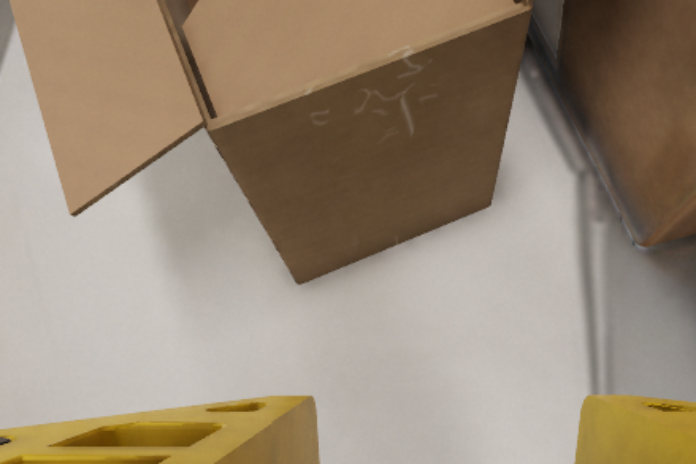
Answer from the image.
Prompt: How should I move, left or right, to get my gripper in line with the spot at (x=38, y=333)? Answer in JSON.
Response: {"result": "left"}

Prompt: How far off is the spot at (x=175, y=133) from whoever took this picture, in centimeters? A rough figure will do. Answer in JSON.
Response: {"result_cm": 18}

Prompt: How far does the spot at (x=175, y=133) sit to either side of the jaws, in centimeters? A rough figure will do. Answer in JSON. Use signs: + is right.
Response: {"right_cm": -8}

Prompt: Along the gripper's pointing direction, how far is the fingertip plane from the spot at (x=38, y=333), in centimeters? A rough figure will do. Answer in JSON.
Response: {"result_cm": 22}

